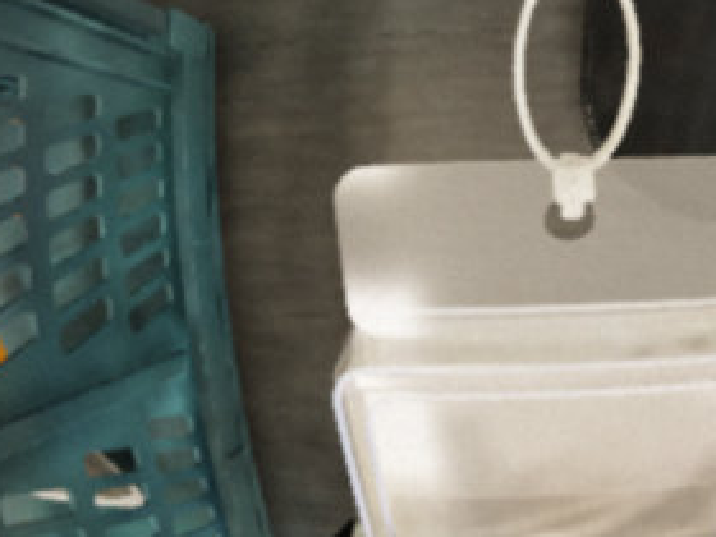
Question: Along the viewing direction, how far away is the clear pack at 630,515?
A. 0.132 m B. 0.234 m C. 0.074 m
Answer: C. 0.074 m

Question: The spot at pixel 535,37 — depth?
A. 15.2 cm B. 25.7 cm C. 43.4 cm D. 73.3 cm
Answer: A. 15.2 cm

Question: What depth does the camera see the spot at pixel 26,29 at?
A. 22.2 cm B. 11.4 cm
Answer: B. 11.4 cm

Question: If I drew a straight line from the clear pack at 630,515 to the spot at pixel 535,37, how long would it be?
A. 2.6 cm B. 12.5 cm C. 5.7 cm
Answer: B. 12.5 cm

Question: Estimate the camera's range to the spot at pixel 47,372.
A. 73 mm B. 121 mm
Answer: B. 121 mm

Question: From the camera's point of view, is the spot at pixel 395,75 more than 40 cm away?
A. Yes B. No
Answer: B. No

